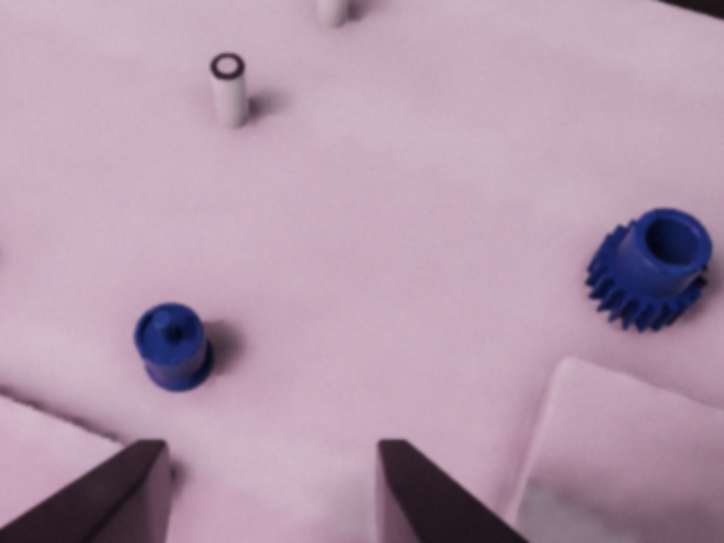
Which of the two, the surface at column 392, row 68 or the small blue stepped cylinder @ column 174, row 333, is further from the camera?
surface at column 392, row 68
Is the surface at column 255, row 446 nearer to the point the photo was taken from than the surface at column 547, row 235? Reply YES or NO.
YES
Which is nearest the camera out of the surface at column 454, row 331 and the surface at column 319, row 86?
surface at column 454, row 331
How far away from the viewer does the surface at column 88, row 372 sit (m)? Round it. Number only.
0.17
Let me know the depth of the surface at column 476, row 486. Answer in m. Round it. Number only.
0.17
